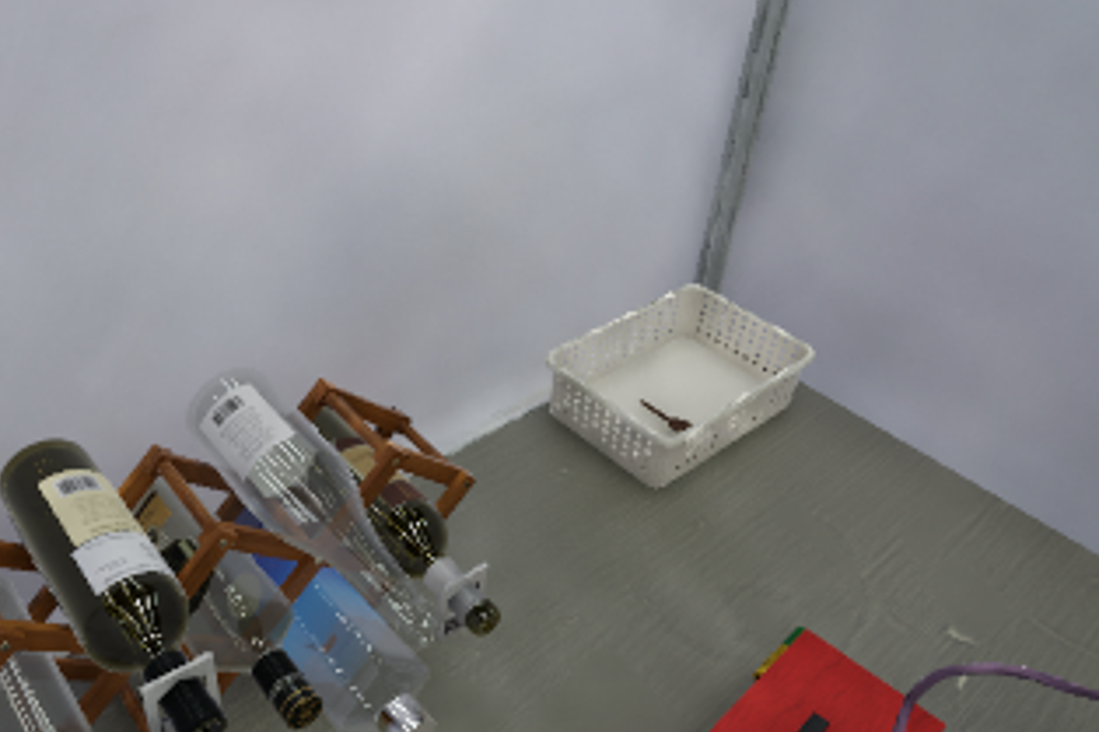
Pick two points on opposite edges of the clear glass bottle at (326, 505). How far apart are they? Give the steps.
Real size ≈ 7.2 cm
Opposite edges: (285, 542), (356, 480)
Apparent size = √((356 − 285)² + (542 − 480)²) = 94 px
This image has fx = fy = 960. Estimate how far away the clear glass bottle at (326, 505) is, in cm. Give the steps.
Depth = focal length × real size / apparent size = 960 × 7.2 / 94 = 73.5 cm
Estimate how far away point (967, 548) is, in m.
1.082
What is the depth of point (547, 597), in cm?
99.0
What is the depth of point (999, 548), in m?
1.085
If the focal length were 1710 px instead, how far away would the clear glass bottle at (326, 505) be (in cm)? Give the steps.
Depth = focal length × real size / apparent size = 1710 × 7.2 / 94 = 131.0 cm
